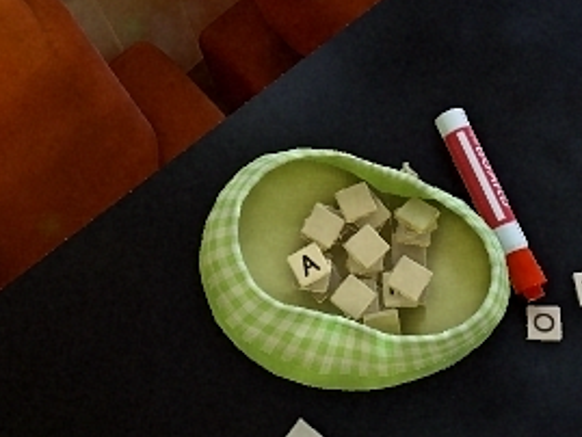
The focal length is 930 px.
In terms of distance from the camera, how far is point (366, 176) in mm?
535

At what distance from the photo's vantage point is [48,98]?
2.285 feet

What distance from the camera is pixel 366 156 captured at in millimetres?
575

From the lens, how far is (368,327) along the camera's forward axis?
48.9cm

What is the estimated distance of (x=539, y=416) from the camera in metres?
0.529

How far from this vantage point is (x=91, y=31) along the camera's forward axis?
0.907m

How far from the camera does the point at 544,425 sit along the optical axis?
1.732ft
